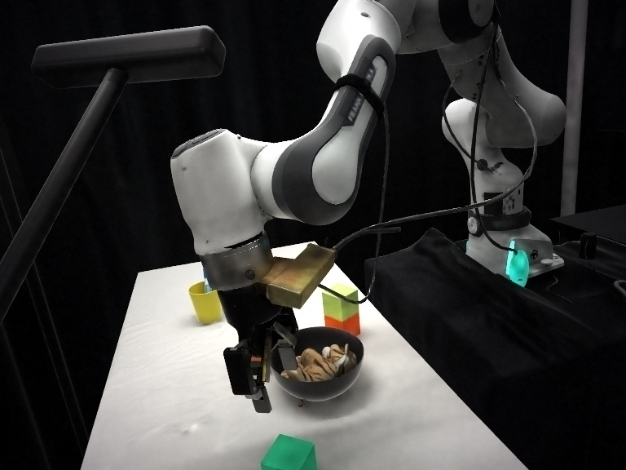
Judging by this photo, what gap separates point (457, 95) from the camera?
175.4 centimetres

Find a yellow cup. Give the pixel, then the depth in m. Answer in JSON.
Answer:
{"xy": [203, 308], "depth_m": 1.011}

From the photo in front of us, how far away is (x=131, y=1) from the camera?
1384 millimetres

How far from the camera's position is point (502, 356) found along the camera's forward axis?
732mm

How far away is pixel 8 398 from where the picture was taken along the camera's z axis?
1140mm

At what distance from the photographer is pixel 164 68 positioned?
34.1cm

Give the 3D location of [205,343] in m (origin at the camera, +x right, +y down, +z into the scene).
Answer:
(-0.235, 0.239, 0.948)

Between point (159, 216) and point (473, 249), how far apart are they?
3.582 ft

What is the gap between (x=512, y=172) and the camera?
916 millimetres

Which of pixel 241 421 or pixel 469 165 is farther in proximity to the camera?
pixel 469 165

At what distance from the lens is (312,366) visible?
0.729 m

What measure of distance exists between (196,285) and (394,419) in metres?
0.582

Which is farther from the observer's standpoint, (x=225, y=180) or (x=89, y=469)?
(x=89, y=469)

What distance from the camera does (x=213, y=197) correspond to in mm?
479

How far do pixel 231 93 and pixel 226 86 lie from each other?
2.9 centimetres

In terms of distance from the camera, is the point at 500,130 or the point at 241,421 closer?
the point at 241,421

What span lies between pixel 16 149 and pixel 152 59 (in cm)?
136.2

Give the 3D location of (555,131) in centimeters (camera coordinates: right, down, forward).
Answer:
(46.4, -19.7, 82.7)
